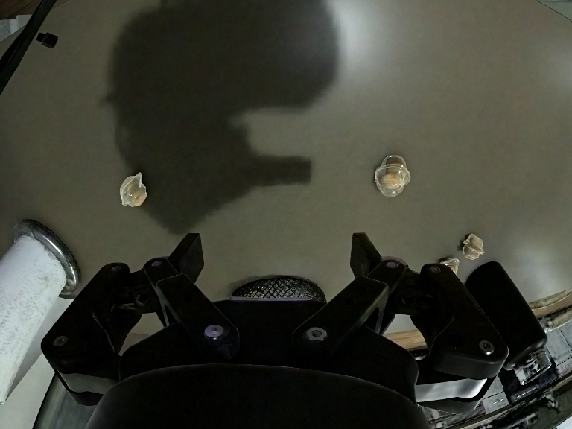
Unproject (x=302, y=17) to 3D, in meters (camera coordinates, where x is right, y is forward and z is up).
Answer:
(0.016, 0.234, 0.201)

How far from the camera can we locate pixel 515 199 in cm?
35.0

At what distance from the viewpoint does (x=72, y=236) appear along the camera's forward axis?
389mm

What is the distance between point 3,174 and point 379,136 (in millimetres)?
625

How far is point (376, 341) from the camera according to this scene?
71 millimetres

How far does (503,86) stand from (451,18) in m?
0.116

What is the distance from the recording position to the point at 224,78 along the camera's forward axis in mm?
270

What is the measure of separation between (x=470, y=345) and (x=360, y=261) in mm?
78

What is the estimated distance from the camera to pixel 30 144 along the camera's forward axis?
0.293 metres

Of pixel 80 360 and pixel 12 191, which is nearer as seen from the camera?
pixel 80 360

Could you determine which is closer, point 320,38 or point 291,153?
point 320,38

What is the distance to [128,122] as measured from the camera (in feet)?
0.954

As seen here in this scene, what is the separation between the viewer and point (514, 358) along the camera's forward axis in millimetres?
282

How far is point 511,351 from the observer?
291mm

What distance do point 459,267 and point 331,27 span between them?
43.2 centimetres

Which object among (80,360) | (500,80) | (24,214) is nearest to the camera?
(80,360)

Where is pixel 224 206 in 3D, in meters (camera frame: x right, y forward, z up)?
(-0.080, 0.358, 0.010)

